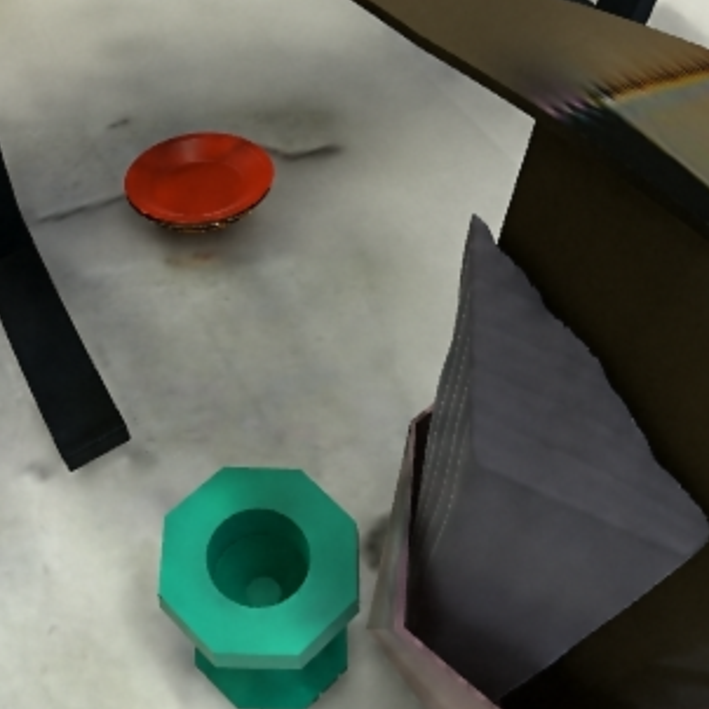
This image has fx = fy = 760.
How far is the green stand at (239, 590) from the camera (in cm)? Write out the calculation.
Physical size ≈ 12.2 cm
Edges: (157, 590), (359, 590)
Apparent size = 359 - 157 = 202 px
Distance = focal length * physical size / apparent size = 760 * 12.2 / 202 = 45.9 cm
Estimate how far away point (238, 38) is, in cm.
101.3
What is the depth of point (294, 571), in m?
0.503
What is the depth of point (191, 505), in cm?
45.1
